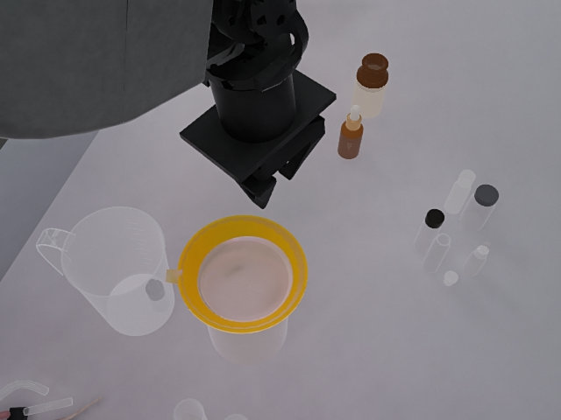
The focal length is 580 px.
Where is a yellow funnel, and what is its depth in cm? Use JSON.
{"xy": [245, 278], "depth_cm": 52.7}
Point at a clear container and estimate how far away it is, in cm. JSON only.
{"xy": [123, 238], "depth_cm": 60.2}
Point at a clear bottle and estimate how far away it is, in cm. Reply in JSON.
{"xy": [479, 212], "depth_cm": 66.1}
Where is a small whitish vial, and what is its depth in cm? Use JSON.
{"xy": [465, 183], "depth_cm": 65.4}
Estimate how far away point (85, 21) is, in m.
0.230
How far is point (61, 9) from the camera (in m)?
0.220
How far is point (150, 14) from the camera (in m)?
0.254
